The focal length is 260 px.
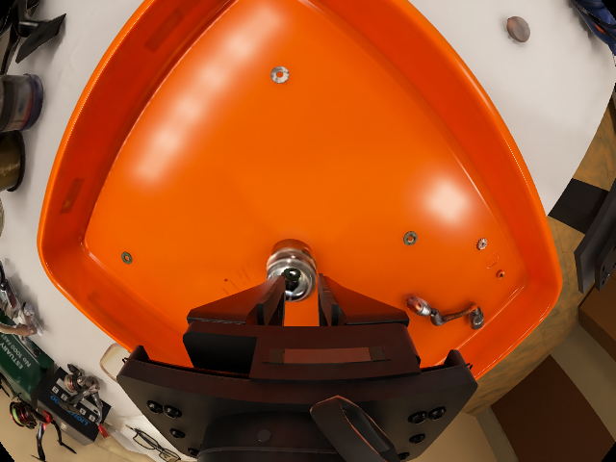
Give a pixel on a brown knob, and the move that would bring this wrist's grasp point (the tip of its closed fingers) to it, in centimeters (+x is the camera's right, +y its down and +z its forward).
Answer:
[521,34], offset (17.5, -19.0, -4.3)

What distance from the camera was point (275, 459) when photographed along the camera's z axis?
0.038 metres

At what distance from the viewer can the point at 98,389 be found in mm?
235

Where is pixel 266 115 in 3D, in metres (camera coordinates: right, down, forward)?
(-0.026, -0.070, 0.145)

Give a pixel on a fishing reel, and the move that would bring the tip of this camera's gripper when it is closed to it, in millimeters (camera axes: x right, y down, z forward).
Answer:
(34, 326), offset (-372, 100, 36)

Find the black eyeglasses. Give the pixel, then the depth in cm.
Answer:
(141,438), 29.7 cm

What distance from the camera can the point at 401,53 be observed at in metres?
0.116

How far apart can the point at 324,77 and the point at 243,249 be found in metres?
0.127

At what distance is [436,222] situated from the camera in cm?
17.6

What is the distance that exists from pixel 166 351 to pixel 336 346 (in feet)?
0.616

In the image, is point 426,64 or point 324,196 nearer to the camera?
point 426,64

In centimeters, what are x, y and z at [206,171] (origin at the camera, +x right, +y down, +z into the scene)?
(-6.6, -3.8, 15.5)

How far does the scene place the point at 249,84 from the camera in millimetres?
137

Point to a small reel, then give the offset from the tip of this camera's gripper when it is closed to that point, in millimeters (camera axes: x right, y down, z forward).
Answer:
[85,388], offset (-330, 204, 75)

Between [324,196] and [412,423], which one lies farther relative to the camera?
[324,196]

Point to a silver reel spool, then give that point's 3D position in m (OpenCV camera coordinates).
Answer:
[300, 258], at (-0.004, 0.016, 0.151)

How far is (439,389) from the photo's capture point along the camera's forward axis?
4.9cm

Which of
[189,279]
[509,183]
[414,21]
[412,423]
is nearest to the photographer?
[412,423]

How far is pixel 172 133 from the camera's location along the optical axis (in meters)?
0.144

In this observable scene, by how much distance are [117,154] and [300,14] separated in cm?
15.7

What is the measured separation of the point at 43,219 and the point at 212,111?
0.150 meters

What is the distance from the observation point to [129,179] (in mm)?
153

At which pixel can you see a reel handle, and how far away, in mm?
[420,304], 188 mm
